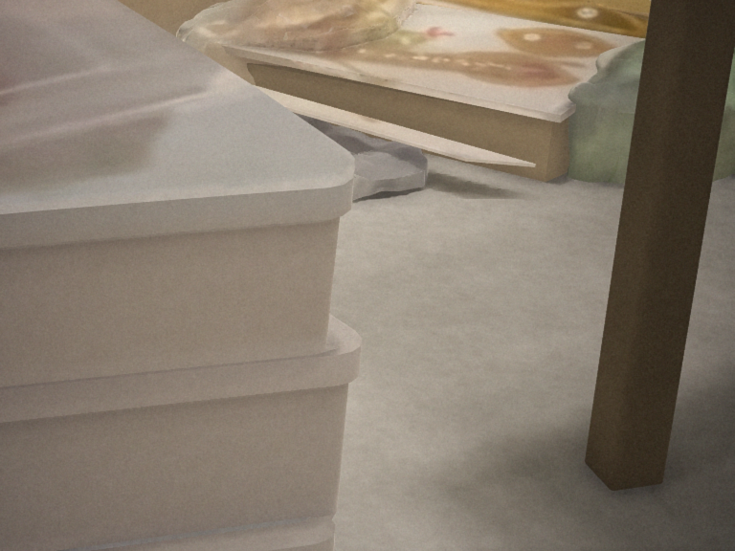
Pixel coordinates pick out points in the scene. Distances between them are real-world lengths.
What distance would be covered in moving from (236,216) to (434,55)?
73.3 centimetres

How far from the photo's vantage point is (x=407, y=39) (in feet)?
3.627

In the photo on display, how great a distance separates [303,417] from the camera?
398 millimetres

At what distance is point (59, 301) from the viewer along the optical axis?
0.362 meters

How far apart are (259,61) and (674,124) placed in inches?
17.67

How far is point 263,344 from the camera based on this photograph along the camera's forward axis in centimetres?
38.2

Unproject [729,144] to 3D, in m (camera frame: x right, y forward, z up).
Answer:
(0.199, 1.069, 0.072)

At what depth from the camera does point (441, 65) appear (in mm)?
1077

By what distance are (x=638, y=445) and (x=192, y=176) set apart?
41.7cm

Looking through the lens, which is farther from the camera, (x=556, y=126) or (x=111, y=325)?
(x=556, y=126)

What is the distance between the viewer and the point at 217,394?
38.6cm

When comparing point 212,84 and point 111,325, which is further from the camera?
point 212,84

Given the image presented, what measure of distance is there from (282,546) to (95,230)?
0.279ft

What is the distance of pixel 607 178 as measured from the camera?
3.465ft

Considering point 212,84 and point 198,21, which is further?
point 198,21

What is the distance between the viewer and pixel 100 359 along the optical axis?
371 millimetres

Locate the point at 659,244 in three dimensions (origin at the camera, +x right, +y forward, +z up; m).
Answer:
(0.107, 0.713, 0.011)
